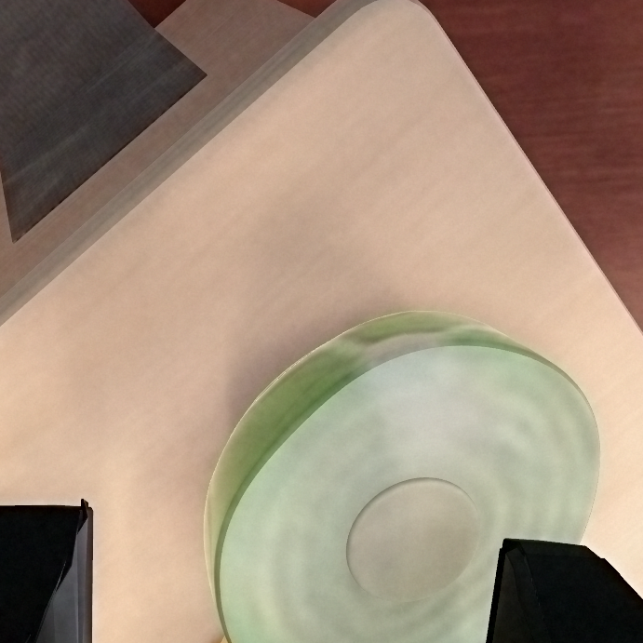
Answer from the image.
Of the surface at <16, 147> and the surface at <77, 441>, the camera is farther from the surface at <16, 147>.
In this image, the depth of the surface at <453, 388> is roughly 14 centimeters.
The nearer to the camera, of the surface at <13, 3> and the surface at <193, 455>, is the surface at <193, 455>.
